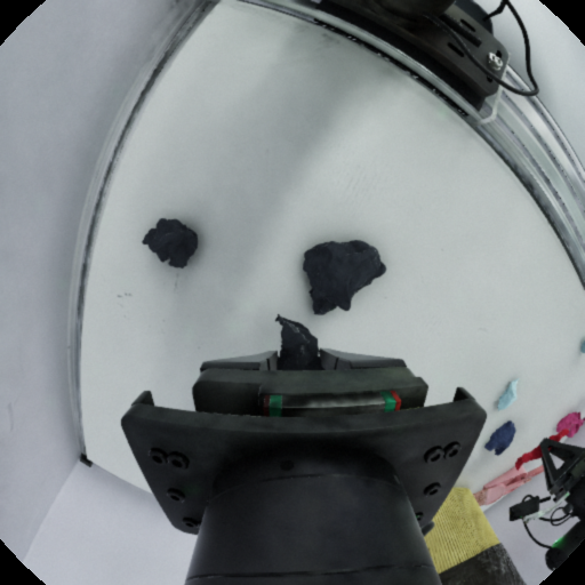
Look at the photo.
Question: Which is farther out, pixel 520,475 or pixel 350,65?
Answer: pixel 520,475

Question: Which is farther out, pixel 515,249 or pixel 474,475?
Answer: pixel 474,475

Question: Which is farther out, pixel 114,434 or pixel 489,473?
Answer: pixel 489,473

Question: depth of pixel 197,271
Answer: roughly 205mm

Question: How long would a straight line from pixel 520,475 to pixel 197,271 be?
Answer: roughly 837mm

